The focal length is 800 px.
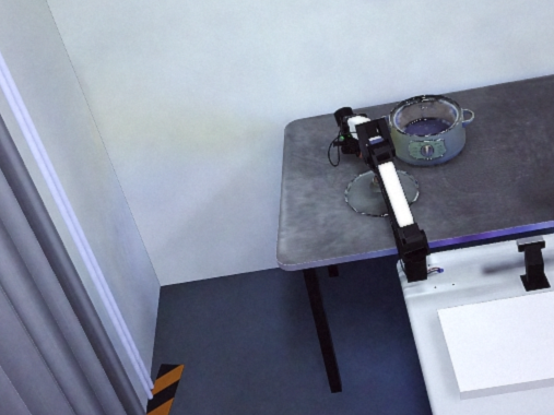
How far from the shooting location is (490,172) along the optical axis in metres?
2.579

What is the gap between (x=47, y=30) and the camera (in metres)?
2.647

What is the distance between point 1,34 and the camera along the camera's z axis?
7.432ft

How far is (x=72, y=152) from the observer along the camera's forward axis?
8.855 ft

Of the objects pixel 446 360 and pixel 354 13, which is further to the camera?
pixel 354 13

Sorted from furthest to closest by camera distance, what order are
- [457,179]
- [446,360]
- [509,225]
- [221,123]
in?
[221,123] → [457,179] → [509,225] → [446,360]

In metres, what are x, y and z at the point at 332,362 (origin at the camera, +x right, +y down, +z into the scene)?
(0.197, 0.546, 2.842)

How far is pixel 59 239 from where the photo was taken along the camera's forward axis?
236.0 centimetres

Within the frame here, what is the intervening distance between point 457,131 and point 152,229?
1380mm

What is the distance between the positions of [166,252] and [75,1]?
117.8 cm

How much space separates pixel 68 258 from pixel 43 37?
2.428 ft

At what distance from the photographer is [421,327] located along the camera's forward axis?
2134mm

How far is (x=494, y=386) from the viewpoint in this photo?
1908 mm

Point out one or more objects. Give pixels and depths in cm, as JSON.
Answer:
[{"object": "pale green electric pot", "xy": [440, 141], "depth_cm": 256.9}]

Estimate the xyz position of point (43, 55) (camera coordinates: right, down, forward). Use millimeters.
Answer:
(-751, -489, 2569)

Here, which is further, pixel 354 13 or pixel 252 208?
pixel 252 208

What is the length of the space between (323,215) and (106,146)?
982mm

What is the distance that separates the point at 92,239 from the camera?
2755mm
